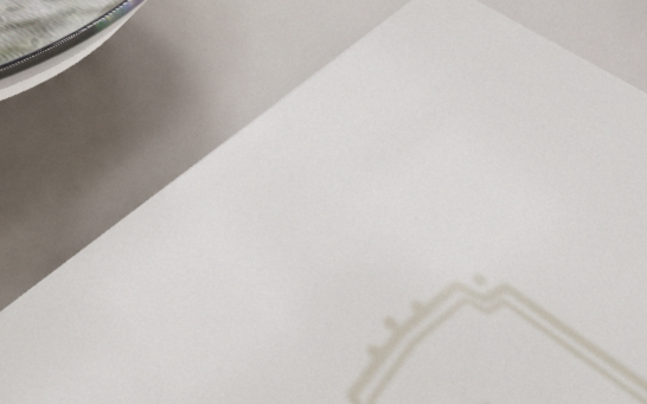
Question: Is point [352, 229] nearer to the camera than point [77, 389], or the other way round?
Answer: Point [77, 389].

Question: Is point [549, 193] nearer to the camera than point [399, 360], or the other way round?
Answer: Point [399, 360].

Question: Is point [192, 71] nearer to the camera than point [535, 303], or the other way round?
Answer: Point [535, 303].

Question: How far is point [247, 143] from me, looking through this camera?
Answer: 0.16m.

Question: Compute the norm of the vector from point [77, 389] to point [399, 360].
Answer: 0.06m.

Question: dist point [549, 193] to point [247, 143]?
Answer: 0.07m.

